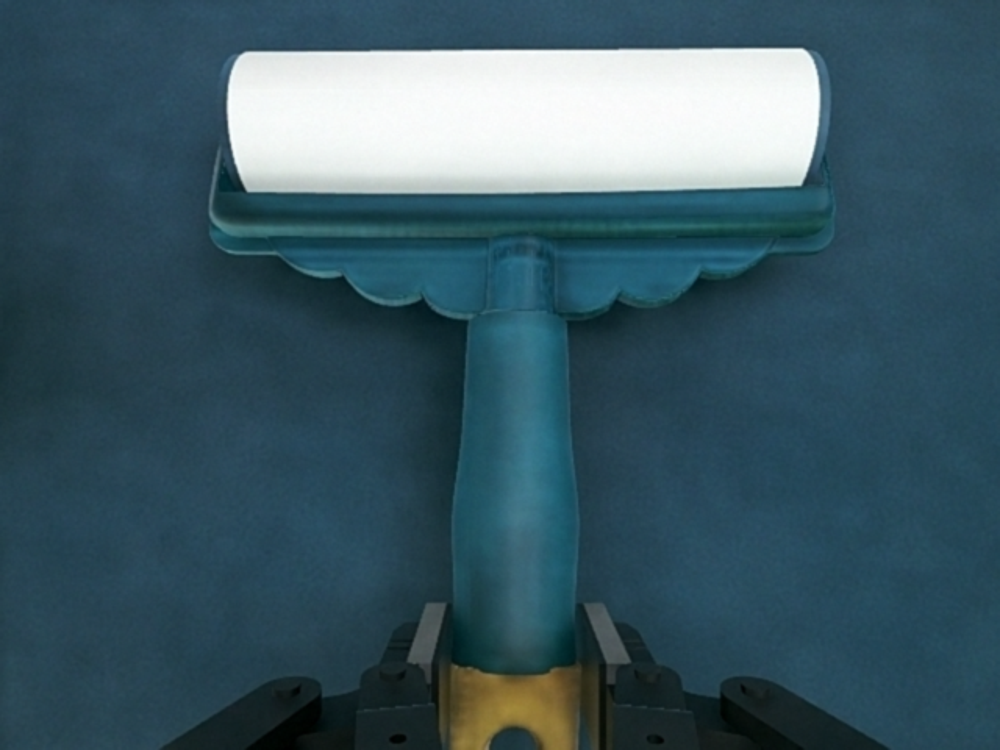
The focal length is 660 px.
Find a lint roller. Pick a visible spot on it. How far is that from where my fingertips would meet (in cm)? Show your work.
Where the fingertips would meet: at (515, 651), depth ≈ 16.1 cm
Lint roller: at (419, 191), depth ≈ 18.4 cm
Ahead = object depth - fingertip depth = 18.4 - 16.1 = 2.3 cm
Right of the fingertips ≈ -2.6 cm
Down from the fingertips ≈ -11.9 cm
Distance = √(ahead² + right² + down²) = √(2.3² + (-2.6)² + (-11.9)²) = 12.4 cm
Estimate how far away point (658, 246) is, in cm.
17.8
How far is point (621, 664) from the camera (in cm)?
13.0
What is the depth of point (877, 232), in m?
0.211
